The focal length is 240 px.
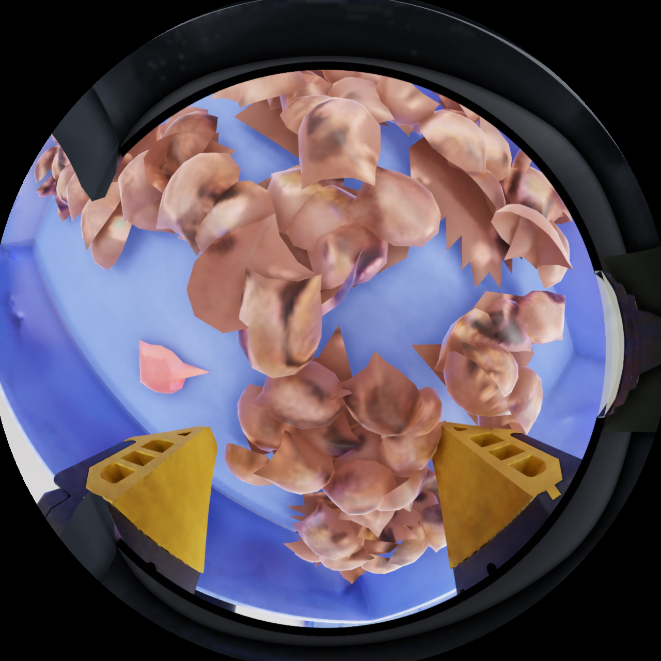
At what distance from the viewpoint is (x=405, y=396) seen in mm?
72

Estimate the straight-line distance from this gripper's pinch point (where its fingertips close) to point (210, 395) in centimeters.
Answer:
5.9

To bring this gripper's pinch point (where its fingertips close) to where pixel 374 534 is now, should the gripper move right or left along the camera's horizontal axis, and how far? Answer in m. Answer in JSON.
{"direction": "right", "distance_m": 0.025}

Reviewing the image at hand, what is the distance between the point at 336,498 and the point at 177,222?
11.4cm

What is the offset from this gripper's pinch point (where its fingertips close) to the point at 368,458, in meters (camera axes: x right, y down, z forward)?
(0.019, 0.007, -0.005)

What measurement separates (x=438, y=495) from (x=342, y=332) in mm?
119

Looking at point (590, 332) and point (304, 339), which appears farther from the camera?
point (590, 332)

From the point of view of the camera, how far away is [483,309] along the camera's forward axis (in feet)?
0.298

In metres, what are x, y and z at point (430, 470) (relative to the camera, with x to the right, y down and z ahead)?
(0.047, 0.066, 0.090)

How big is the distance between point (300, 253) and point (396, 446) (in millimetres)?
81

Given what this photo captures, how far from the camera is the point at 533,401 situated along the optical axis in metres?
0.077

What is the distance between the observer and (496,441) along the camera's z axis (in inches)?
2.49

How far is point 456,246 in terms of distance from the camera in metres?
0.098

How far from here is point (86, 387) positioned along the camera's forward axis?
0.086 meters

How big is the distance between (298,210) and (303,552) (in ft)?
0.560

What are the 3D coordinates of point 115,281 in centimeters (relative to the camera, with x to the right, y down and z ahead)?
(-11.8, -2.7, 8.9)

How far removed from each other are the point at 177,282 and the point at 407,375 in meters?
0.118

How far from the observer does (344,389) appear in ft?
0.269

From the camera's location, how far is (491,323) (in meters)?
0.085

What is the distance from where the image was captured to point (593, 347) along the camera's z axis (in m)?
0.093

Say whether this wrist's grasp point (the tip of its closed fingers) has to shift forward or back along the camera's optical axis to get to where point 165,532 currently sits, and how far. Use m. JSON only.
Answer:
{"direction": "back", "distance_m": 0.051}

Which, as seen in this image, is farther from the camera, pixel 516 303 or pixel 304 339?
pixel 516 303

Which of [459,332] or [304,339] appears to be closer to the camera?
[304,339]

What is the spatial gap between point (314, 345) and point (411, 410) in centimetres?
3.9

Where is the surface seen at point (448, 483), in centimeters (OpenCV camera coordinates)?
(4.5, 5.9, 6.9)
